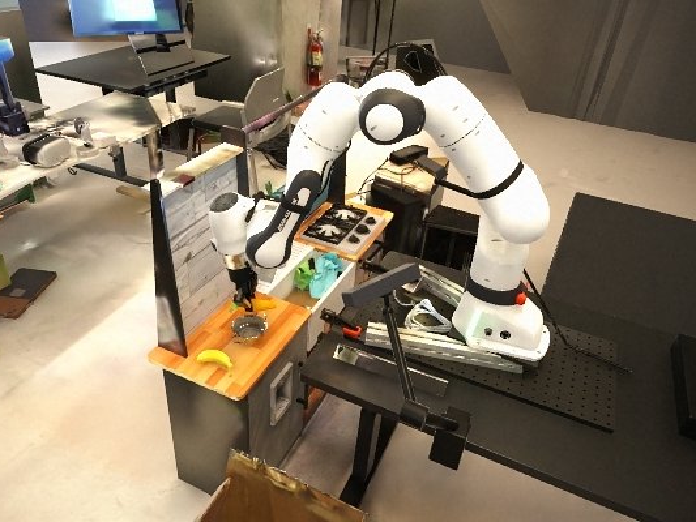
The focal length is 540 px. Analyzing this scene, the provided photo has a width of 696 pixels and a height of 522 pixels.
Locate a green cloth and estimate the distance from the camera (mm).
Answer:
(306, 268), 1840 mm

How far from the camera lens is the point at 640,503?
1.018 m

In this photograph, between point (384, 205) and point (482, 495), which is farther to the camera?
point (384, 205)

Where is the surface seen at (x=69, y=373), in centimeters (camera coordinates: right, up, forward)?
(-108.8, -44.2, 207.7)

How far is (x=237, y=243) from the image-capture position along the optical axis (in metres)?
1.244

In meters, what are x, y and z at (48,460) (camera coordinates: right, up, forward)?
(-0.992, -0.661, 1.759)

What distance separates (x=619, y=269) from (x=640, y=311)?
0.908 feet

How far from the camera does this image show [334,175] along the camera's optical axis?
215.5 centimetres

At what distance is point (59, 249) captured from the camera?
2.776 m

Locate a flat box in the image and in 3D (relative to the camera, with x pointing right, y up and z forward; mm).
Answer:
(8, 299), at (-1528, -173, 2377)

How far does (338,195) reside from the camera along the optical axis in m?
2.191

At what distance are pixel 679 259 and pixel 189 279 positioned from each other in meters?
2.038

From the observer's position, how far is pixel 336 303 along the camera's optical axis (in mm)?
1815

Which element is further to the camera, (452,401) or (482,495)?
(482,495)

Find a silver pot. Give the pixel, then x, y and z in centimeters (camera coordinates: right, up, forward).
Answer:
(242,332), at (-29.7, -19.9, 151.1)

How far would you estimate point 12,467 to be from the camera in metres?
1.722

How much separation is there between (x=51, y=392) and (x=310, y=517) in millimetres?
1198

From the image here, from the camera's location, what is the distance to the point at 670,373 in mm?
1321

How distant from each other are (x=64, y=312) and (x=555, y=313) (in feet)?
6.654

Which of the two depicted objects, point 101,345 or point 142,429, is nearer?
point 142,429
